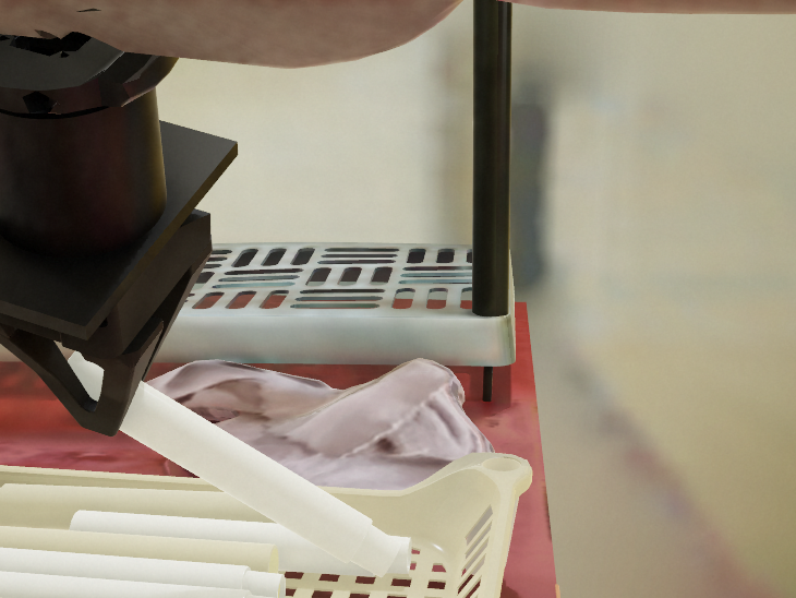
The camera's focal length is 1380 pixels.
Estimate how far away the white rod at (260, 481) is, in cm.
50.4
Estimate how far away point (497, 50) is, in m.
0.763
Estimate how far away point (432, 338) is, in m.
0.810
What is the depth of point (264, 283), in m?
0.900
